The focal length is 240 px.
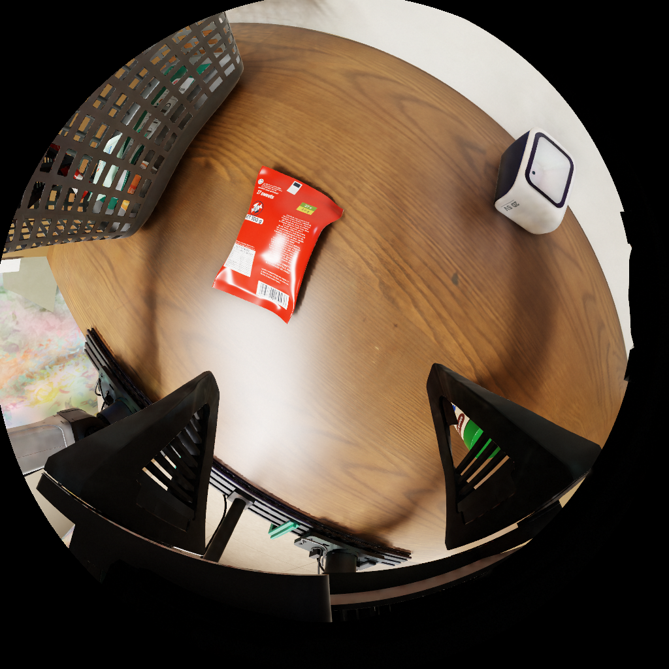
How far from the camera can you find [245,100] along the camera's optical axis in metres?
0.21

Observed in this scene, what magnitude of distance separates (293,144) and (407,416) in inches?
15.59

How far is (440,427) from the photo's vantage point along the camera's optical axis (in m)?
0.09

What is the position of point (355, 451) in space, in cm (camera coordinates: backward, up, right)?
(-31.7, -17.3, 3.1)

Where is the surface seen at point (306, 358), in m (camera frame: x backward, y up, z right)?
(-0.291, -0.030, -0.035)

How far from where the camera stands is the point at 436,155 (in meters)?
0.22

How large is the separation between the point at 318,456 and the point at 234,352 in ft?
0.64

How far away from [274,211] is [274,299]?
0.10 m

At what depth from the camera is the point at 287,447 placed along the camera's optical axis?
12.72 inches

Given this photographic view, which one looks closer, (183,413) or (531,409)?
(183,413)

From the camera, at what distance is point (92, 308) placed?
0.30 meters

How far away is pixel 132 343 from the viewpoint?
0.31 m

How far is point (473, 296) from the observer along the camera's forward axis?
26.1cm

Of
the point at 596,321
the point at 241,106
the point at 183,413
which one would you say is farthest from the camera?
the point at 596,321

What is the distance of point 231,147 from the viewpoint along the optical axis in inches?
9.23

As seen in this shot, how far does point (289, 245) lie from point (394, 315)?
0.14 metres

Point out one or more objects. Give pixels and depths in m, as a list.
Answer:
- white barcode scanner (530,190): 0.169 m
- red snack packet (290,231): 0.227 m
- grey plastic basket (196,115): 0.185 m

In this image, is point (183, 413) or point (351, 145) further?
point (351, 145)
